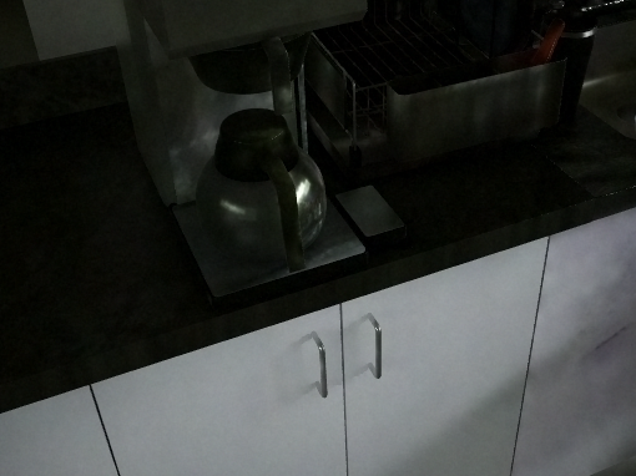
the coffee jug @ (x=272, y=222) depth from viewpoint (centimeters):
102.0
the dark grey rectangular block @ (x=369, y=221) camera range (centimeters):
112.0
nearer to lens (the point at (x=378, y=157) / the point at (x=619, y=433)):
point at (x=378, y=157)
